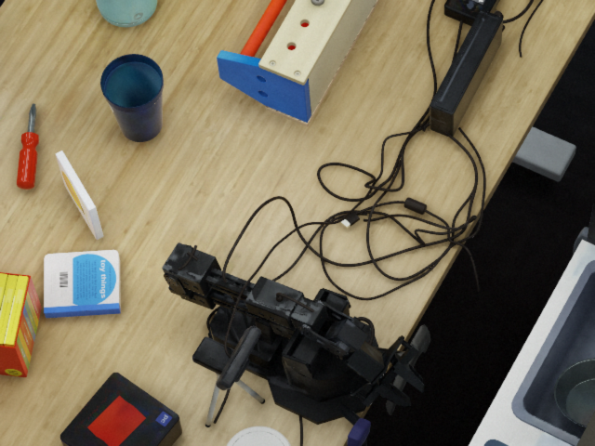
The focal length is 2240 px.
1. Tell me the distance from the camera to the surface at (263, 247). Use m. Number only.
3.05
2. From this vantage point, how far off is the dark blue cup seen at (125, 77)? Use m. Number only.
3.09
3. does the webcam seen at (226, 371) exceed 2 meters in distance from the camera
Yes.
